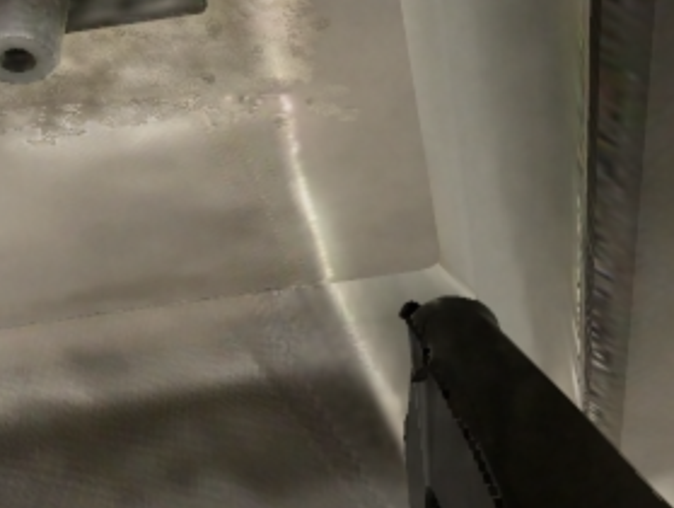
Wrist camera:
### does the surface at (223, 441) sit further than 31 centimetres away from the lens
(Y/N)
Y.

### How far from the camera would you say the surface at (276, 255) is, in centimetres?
Looks like 41.5 centimetres.

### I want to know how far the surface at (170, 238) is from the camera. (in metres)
It's roughly 0.400 metres from the lens.

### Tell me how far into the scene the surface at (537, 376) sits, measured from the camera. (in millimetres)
Estimated at 81 millimetres.

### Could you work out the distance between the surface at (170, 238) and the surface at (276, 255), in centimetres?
I'd say 3.6 centimetres.

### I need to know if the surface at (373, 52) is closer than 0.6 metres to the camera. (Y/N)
Y.

